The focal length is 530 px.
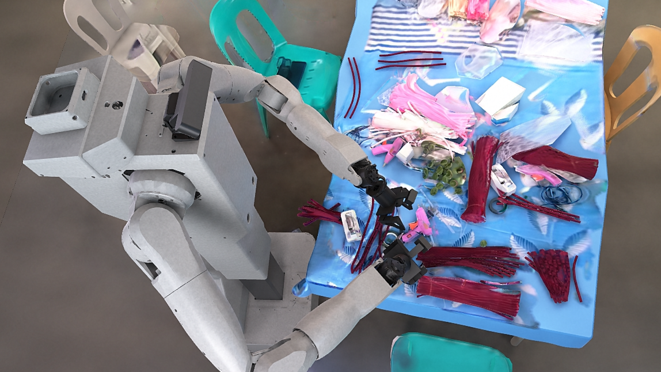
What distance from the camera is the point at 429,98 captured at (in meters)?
1.948

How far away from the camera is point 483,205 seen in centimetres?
176.0

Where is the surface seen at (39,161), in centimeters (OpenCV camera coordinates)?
(-61.3, -5.2, 110.3)

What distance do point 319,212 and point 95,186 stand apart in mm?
786

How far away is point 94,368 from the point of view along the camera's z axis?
244.8cm

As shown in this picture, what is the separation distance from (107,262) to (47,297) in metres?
0.337

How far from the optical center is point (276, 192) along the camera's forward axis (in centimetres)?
276.8

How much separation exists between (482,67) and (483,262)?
0.796 m

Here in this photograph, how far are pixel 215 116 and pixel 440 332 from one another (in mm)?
1562

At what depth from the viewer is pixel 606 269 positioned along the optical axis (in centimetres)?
238.1

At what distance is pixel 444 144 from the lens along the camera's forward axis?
6.240 feet

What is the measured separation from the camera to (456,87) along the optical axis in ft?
6.601

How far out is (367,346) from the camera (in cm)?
234.7

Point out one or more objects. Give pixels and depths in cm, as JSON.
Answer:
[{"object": "white wrapping sheet", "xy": [540, 45], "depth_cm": 208.5}, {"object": "teal chair", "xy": [325, 82], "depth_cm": 256.6}, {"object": "pink wrapper", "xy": [507, 5], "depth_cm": 217.8}, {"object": "white tape dispenser", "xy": [353, 226], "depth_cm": 183.2}]

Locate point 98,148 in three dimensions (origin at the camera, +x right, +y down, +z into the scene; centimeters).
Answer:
(-48.0, -7.7, 108.6)

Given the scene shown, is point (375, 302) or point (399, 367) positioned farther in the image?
point (399, 367)

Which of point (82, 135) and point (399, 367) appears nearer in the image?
point (82, 135)

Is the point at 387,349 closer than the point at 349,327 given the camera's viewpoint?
No
